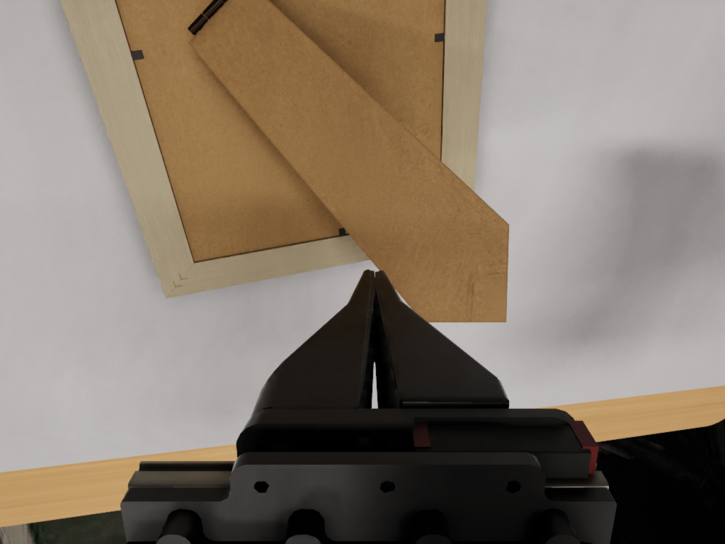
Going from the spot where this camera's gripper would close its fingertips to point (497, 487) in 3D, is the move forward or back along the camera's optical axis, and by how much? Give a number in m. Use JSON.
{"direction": "back", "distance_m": 0.094}

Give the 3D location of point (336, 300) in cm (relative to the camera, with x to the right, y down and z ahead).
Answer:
(-1.8, 2.0, 40.7)

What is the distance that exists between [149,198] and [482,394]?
25.1cm

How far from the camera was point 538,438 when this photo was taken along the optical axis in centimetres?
10.0

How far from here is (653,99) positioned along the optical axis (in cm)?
36.7

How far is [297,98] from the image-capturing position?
0.266m

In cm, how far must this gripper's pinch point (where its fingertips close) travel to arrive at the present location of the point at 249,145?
15.8

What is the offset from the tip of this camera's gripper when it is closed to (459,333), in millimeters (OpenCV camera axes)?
(73, 36, 270)

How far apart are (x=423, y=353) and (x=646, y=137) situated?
330 mm

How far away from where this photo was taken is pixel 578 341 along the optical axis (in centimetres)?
49.6

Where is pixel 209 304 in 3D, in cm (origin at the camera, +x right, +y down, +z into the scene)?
(-10.1, 2.2, 38.4)

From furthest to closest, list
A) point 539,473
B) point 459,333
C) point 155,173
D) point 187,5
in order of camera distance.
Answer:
1. point 459,333
2. point 155,173
3. point 187,5
4. point 539,473

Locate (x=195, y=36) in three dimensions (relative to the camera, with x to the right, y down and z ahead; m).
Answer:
(-0.077, -0.109, 0.268)

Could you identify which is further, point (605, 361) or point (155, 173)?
point (605, 361)

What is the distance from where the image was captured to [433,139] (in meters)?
0.330

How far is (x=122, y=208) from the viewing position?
0.329m

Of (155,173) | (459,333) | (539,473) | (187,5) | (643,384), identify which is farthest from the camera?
(643,384)

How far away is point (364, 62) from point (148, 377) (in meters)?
0.263

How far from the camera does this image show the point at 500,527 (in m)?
0.095

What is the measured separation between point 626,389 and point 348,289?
1.054 feet

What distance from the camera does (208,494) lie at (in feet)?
0.310

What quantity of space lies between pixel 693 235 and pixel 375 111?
31.8 cm

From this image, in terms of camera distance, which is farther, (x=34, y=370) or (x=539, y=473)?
(x=34, y=370)

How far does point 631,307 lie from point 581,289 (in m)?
0.061

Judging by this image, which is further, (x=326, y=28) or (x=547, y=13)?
(x=547, y=13)

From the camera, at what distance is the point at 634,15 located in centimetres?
33.1

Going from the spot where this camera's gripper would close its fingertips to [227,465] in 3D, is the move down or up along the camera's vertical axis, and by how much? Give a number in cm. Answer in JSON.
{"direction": "down", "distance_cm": 2.1}
